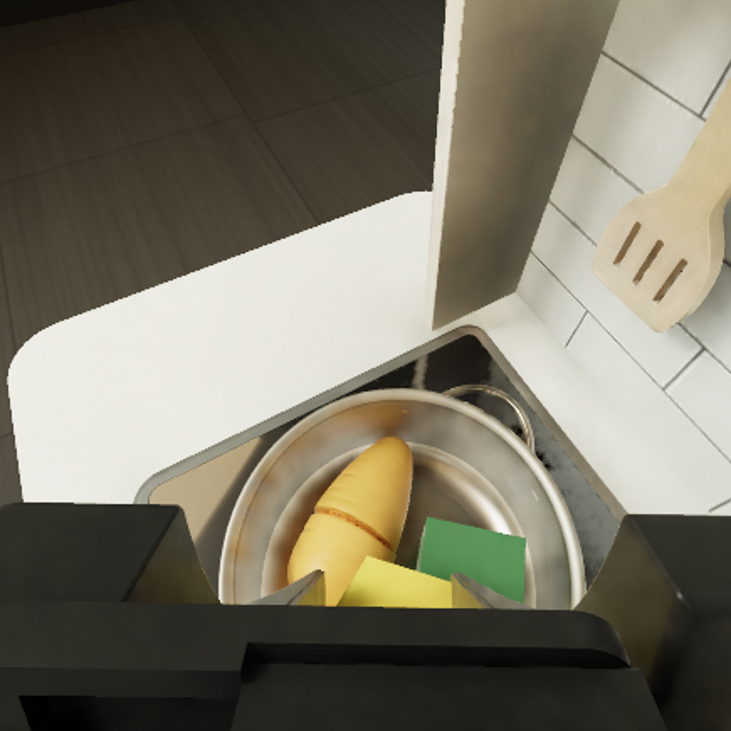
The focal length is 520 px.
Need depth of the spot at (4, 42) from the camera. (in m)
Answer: approximately 1.458 m
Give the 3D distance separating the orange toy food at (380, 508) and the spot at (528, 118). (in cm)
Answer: approximately 16.2 cm
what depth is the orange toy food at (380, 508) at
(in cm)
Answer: approximately 21.2 cm
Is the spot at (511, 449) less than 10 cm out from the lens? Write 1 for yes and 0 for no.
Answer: 0
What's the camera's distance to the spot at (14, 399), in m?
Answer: approximately 0.283 m
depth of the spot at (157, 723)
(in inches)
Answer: approximately 1.9 in
